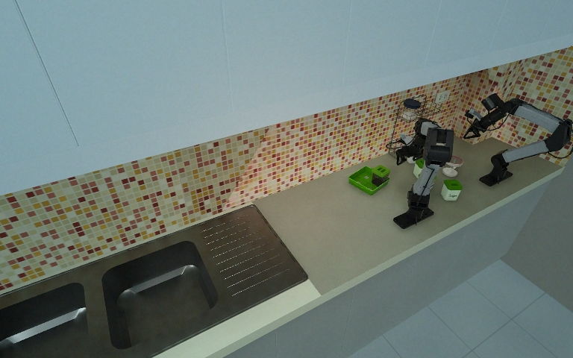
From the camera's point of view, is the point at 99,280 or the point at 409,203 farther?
the point at 409,203

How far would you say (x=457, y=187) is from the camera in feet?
5.20

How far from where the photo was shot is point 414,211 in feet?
4.82

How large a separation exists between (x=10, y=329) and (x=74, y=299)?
216 millimetres

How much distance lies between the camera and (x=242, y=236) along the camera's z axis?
1.42 m

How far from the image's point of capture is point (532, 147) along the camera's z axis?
1.56 metres

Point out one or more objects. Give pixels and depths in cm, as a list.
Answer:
- soy sauce container [378, 173]: 166.8 cm

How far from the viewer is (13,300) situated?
1174 mm

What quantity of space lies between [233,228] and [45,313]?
0.76m

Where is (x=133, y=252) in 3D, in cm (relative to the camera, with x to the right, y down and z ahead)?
(-62.4, 30.1, 135.0)

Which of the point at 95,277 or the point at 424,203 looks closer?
the point at 95,277

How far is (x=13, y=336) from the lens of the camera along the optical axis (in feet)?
3.98

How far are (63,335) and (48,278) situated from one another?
219 mm

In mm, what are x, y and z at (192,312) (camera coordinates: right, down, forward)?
(-376, 533, 1315)

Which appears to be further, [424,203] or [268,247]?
[424,203]

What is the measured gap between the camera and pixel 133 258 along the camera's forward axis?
132.6 cm

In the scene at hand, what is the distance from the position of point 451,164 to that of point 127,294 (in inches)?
65.73

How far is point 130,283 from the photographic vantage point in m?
1.37
